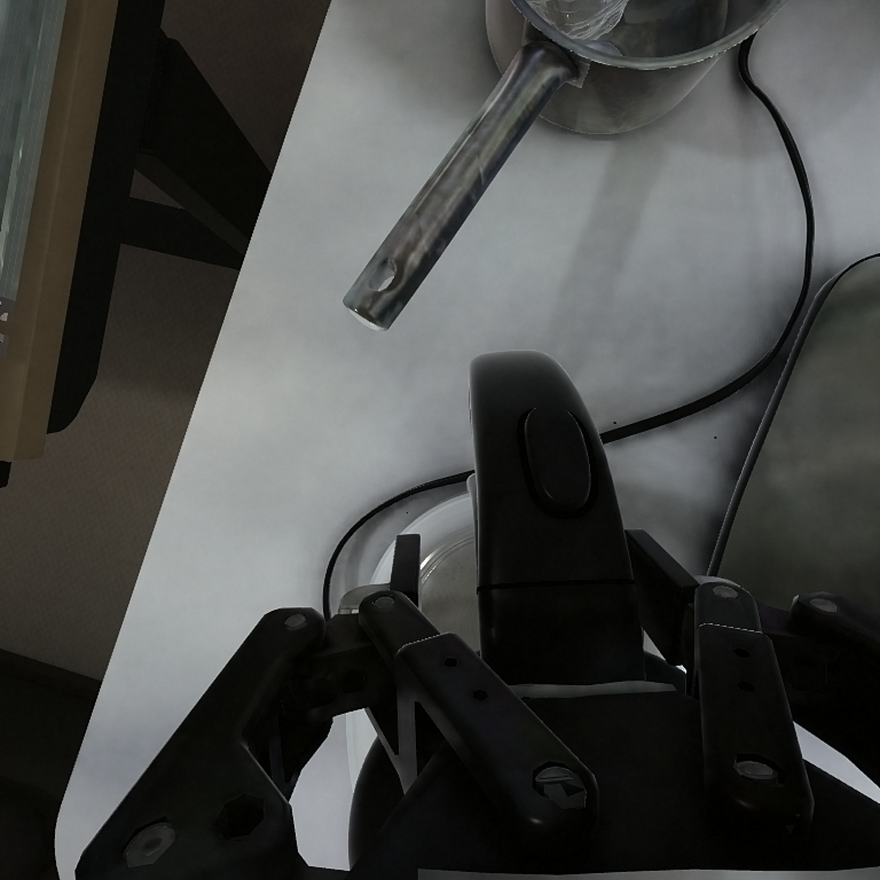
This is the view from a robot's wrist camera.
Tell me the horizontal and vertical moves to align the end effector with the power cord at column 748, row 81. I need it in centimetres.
right: 15.8 cm, then up: 20.7 cm
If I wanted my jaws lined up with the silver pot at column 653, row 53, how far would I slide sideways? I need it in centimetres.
right: 10.6 cm
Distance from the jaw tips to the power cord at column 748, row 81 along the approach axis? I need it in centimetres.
17.5 cm
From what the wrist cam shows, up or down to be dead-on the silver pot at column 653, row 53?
up
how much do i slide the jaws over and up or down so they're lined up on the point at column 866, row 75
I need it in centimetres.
right: 23.2 cm, then up: 21.4 cm
